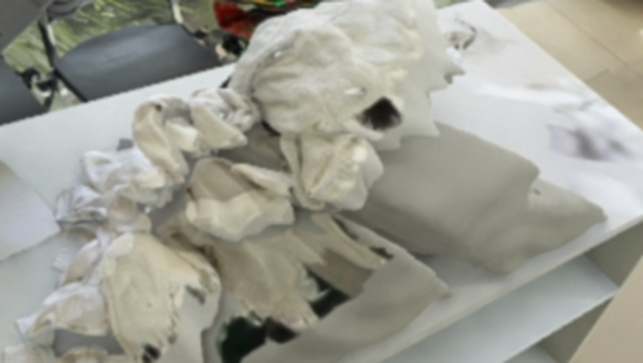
Operator: Find which of the point at (587, 223) and the point at (352, 36) lies farther from the camera.
Robot: point at (587, 223)
Operator: Find which of the point at (212, 357) and the point at (428, 290) lies farther from the camera.
Robot: point at (428, 290)
Operator: In the actual world, the point at (352, 36) is how far from the point at (147, 324), in inches? Leave out the unit.
Robot: 19.8
Operator: What depth would a depth sensor at the camera report for the point at (317, 143), in inches? Leave out the unit.
Robot: 45.1
Operator: Please determine how far apart the point at (424, 91) and the point at (587, 223) are. Use inches. Leave out the unit.
Robot: 24.9
Operator: For this image, determine the depth of the point at (424, 91). Use inches. Leave out the unit.
Robot: 46.2
Operator: What's the z-distance of the point at (147, 324) from the camera, in inches? Leave out the unit.
Robot: 45.1
Operator: How far is it from the point at (212, 357) over to the point at (317, 143), in inches? Leave out the unit.
Robot: 13.7
